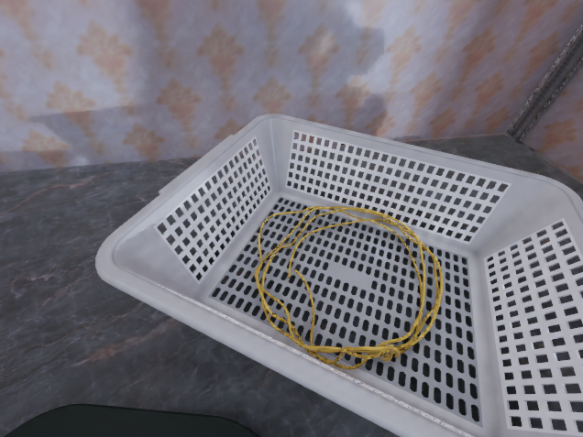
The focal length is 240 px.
Query: How far into the scene is the surface at column 103, row 348, counting from the camera?
Result: 219 millimeters
Query: Please give distance of the surface at column 276, row 49 from the surface at column 103, row 348.
Result: 414 millimeters
Query: At what distance from the camera does the yellow cable seen at column 390, row 347 appear?
Result: 169 millimeters
Query: depth of the white plastic basket seen at column 534, row 205
Result: 253 millimeters
Query: How far is the white plastic basket seen at column 534, row 205 away from the yellow cable seen at column 390, row 347?
Result: 229 millimeters
Query: How much distance separates the camera from the surface at column 338, row 365?
Result: 211 millimeters
Query: From where this photo was taken, how far away is the surface at column 115, row 27?
Result: 295 millimeters
